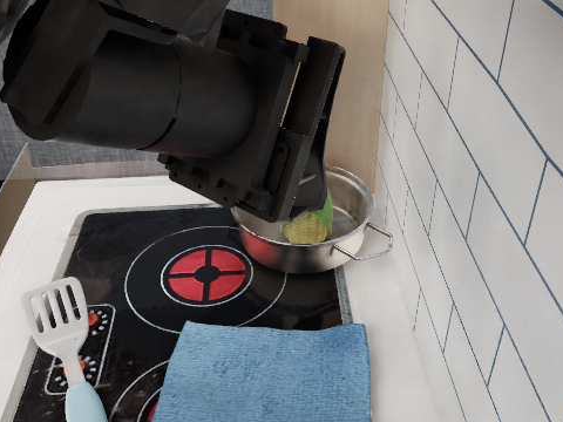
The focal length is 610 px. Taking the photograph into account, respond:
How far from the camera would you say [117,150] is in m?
0.596

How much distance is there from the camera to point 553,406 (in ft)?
0.628

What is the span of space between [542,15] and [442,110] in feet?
0.354

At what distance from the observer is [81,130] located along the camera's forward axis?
0.242m

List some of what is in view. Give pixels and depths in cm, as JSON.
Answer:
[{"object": "slotted spatula", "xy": [62, 347], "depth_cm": 36.1}]

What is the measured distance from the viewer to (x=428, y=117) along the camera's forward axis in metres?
0.318

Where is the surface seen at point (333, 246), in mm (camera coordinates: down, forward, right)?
(23, 392, 34)

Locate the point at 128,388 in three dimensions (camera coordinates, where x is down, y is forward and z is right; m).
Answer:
(0.098, 0.339, -0.084)

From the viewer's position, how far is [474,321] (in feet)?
0.860

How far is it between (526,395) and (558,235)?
0.065 metres

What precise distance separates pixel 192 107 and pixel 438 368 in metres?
0.186

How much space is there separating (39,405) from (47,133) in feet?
0.544

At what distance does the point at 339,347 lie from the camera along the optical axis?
347mm

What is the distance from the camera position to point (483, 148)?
241 mm

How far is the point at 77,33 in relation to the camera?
0.745 feet

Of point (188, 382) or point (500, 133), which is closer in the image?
point (500, 133)

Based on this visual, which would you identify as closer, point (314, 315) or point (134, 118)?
point (134, 118)

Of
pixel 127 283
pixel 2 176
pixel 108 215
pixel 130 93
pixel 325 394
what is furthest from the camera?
pixel 2 176
